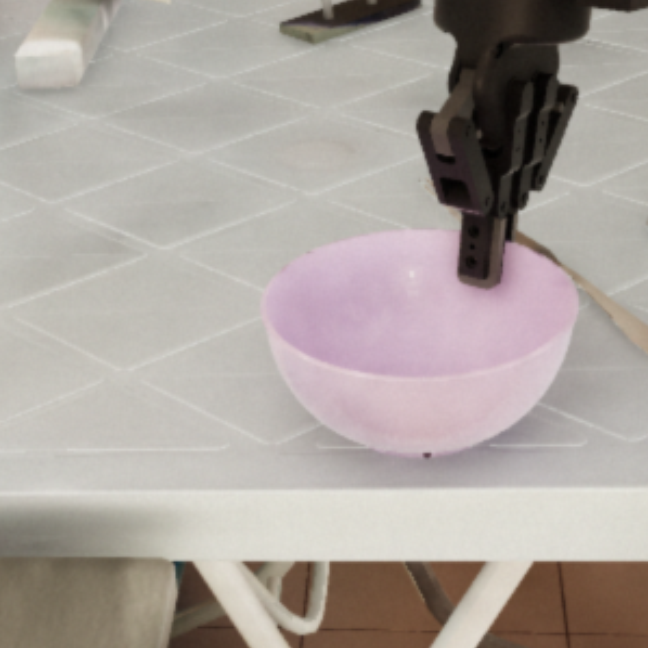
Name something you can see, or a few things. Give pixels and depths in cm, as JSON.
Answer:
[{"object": "stand", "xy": [367, 11], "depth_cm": 131.5}, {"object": "purple bowl", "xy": [358, 347], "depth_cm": 81.7}, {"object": "silver rectangular bar", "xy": [70, 37], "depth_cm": 124.7}]

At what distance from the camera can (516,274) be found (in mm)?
801

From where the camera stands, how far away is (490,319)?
32.02 inches

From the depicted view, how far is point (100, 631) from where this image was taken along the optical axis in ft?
2.158

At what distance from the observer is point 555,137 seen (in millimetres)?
818

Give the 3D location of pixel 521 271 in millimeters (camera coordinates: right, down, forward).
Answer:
(99, -26, 799)

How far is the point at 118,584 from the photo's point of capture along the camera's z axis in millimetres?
686

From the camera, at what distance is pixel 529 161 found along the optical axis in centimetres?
79.0

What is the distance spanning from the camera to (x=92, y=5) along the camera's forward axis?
131.6 centimetres

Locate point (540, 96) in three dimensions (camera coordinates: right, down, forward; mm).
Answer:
(105, -111, 780)

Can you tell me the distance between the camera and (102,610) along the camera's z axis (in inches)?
26.39
